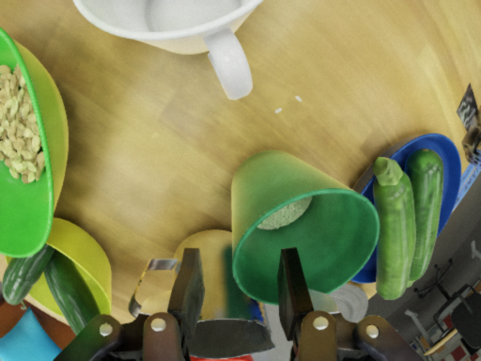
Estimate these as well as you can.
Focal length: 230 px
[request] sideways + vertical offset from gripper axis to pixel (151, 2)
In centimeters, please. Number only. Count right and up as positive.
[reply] (-5.7, 14.1)
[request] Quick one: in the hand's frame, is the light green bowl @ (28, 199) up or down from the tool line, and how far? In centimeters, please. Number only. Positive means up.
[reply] 1.4
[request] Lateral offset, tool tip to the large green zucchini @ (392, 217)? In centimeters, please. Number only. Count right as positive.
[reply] 11.9
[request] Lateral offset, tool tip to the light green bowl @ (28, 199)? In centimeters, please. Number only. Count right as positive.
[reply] -17.4
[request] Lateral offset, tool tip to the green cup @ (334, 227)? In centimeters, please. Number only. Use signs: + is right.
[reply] 6.0
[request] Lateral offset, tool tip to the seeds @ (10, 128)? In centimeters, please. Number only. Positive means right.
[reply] -17.7
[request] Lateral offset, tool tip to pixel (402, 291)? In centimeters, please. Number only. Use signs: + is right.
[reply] 18.1
